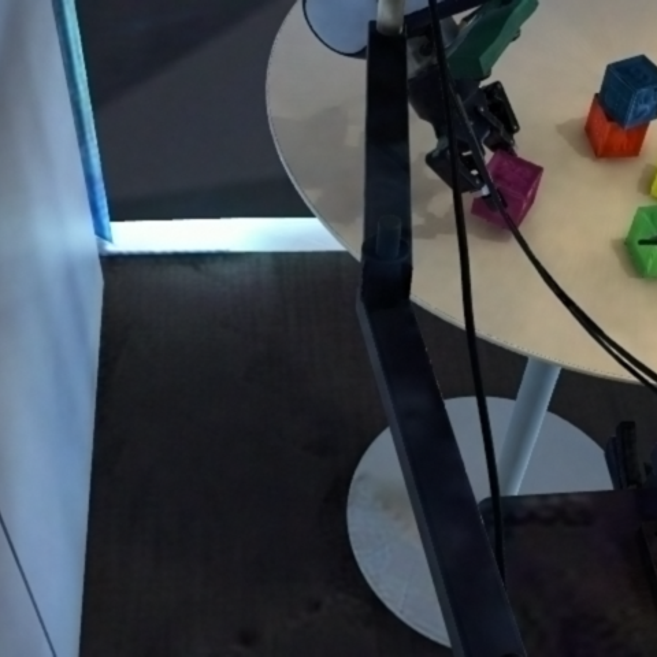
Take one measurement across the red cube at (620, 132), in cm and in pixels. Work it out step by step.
Real size ≈ 7.5 cm
Edge pixels: (586, 121), (643, 140)
Size in the image = √((643 − 586)² + (140 − 121)²) = 60 px
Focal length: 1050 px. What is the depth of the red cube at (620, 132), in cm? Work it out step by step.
Depth = focal length × real size / size in the image = 1050 × 7.5 / 60 = 131.2 cm
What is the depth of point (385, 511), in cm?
212.3
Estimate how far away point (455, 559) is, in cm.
43.7
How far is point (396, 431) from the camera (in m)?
0.486
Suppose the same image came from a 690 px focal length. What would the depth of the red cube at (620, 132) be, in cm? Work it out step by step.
Depth = focal length × real size / size in the image = 690 × 7.5 / 60 = 86.2 cm
